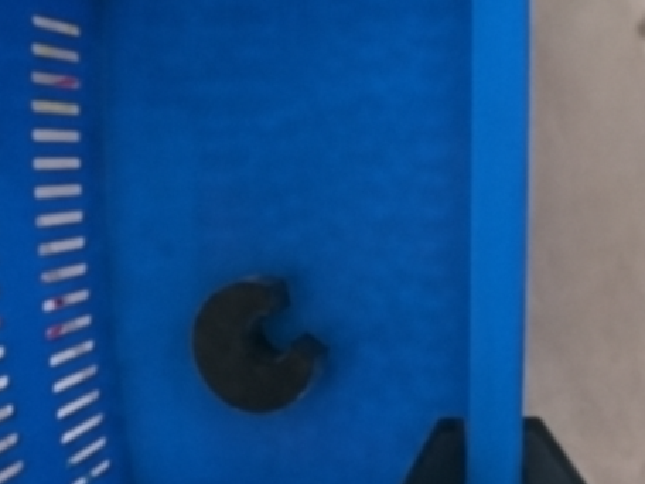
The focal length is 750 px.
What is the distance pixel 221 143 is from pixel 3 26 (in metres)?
0.053

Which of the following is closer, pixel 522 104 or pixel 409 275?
pixel 522 104

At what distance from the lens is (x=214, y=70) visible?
15.7 centimetres

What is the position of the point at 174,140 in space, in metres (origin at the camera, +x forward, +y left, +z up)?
(0.162, 0.033, 0.022)

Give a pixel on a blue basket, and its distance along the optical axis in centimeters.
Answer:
[269, 94], 15.3 centimeters

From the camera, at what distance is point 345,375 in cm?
15.4

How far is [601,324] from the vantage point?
7.05 inches

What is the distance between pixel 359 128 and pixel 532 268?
6.5 centimetres

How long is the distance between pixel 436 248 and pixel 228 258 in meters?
0.045

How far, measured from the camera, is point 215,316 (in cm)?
14.8

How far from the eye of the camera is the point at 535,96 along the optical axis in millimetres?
179

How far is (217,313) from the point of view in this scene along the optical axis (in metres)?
0.147

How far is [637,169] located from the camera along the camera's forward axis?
172 mm

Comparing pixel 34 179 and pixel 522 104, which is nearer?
pixel 522 104

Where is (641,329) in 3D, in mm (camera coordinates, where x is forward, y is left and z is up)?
(176, -80, -21)

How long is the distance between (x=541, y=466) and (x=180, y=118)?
0.107 metres

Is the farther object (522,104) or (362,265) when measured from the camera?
(362,265)

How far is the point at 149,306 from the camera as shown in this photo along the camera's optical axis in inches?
6.67
